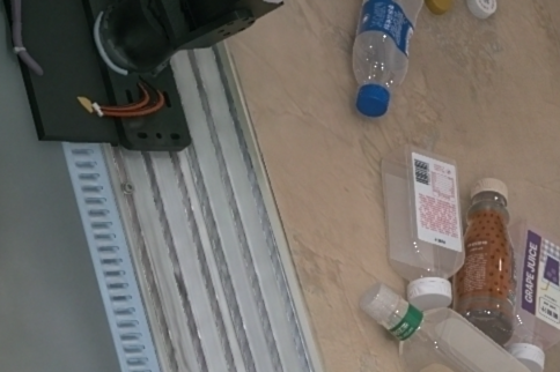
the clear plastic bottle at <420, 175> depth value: 2.0 m
